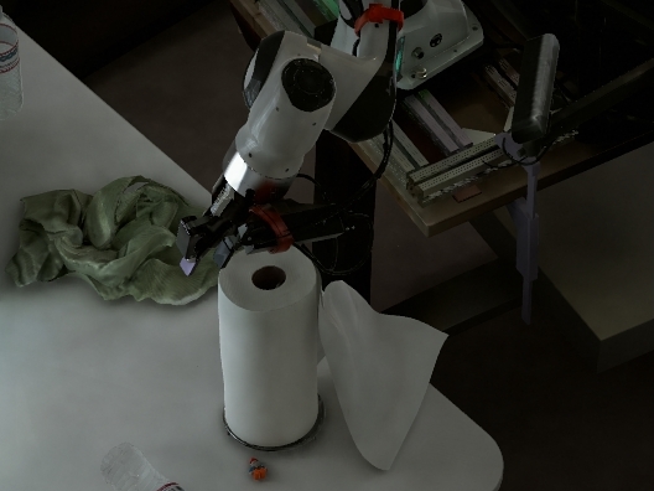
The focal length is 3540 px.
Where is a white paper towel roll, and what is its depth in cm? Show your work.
Location: (264, 341)
Opposite edges: (266, 446), (347, 284)
Span in the image = sqrt((347 - 266)^2 + (446 - 284)^2) = 181 px
Real span ≈ 24.2 cm
Distance = focal length * real span / span in the image = 3540 * 24.2 / 181 = 473.3 cm
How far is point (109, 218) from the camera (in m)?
4.934
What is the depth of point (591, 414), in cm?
571.3
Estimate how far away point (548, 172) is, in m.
5.020
